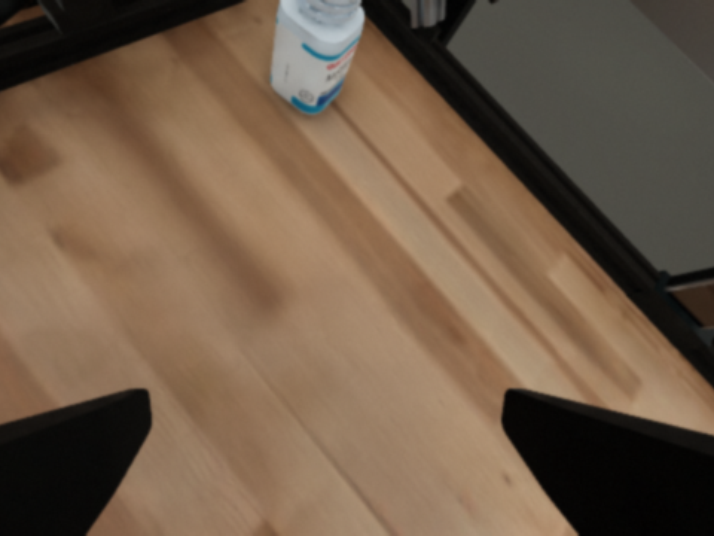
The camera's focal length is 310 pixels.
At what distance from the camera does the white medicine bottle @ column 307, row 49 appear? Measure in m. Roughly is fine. 0.19
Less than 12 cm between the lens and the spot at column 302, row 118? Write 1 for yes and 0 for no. 0
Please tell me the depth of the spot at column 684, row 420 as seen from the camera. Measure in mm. 284
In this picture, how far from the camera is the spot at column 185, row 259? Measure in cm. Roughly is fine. 18
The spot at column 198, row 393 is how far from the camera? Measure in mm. 160
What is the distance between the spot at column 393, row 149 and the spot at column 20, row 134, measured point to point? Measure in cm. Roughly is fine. 25
